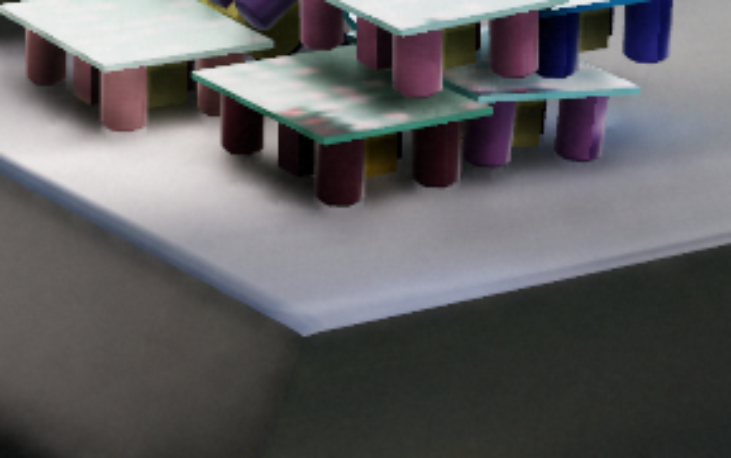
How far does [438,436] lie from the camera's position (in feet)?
2.51

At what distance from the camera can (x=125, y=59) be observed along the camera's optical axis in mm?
825

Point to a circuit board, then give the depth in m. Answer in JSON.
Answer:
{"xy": [400, 1], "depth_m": 0.798}

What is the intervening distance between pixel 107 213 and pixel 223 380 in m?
0.05

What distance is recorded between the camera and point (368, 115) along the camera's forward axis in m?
0.79

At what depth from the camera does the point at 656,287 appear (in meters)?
0.77

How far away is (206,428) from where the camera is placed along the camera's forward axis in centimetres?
75.5

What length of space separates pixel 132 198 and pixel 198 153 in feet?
0.11

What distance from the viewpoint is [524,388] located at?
0.77 meters

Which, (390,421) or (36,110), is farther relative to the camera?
(36,110)

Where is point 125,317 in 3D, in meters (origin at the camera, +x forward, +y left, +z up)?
(0.773, 0.047, -0.017)

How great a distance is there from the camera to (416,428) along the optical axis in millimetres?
760

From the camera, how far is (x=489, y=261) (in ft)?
2.48

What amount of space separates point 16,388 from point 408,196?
0.302 feet

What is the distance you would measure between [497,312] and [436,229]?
0.03 m

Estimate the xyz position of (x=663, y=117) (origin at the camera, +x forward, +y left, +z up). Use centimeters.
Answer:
(84.9, -6.4, 2.4)
